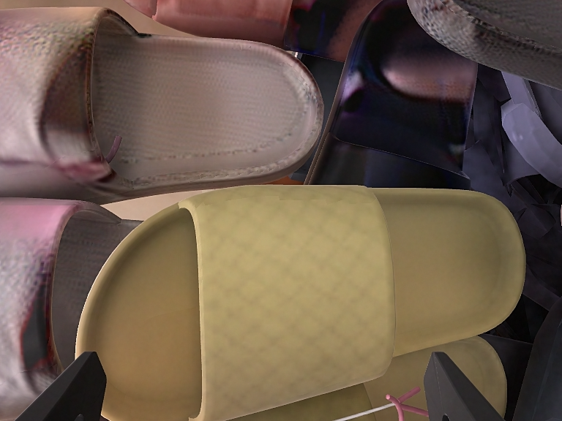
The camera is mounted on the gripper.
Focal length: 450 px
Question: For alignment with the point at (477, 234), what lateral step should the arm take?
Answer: 4.7 inches to the right.

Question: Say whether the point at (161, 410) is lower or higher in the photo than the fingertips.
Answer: Lower.

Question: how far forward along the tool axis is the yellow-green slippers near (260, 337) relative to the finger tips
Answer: Approx. 1.5 inches.

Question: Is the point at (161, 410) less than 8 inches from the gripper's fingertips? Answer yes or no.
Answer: Yes.

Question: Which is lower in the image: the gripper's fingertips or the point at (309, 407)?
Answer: The point at (309, 407).

